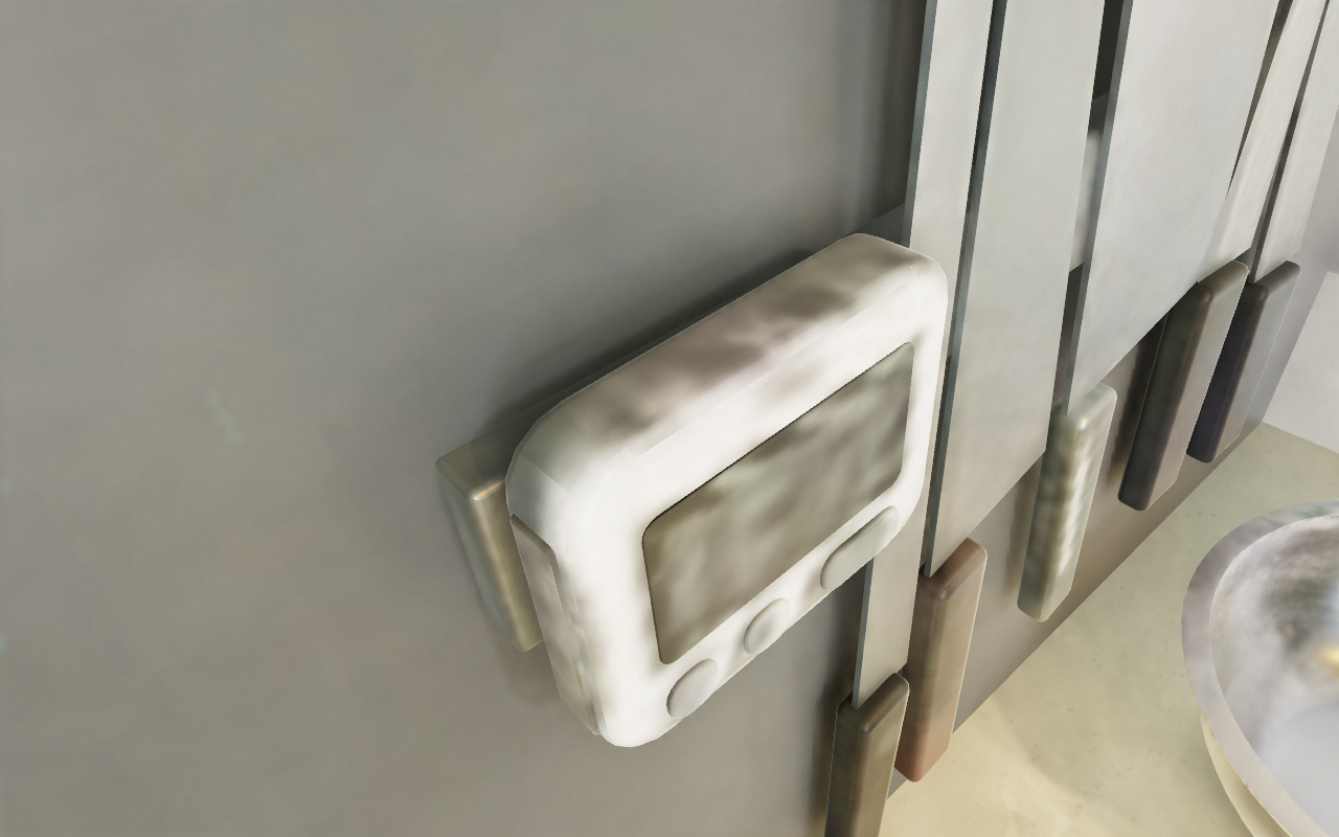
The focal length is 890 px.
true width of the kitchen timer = 0.084 meters
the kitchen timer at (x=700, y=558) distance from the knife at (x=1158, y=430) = 0.260 meters
